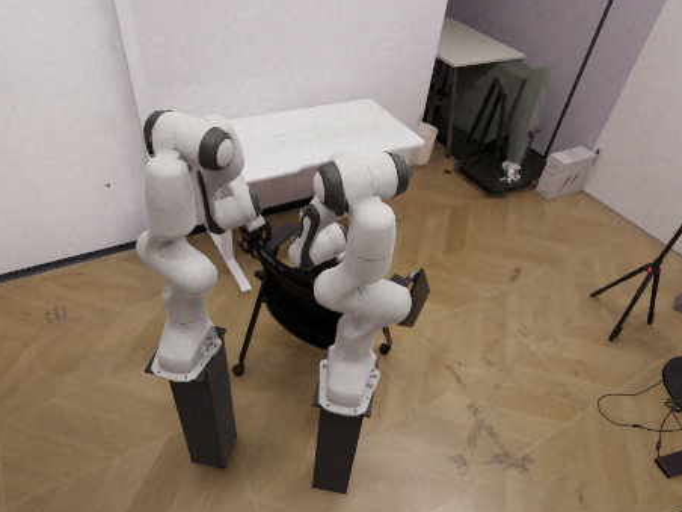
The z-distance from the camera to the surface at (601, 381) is 2.40 meters.
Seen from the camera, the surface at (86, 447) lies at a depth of 1.96 meters.
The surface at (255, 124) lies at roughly 2.59 meters from the camera.
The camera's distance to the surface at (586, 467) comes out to 2.05 meters.
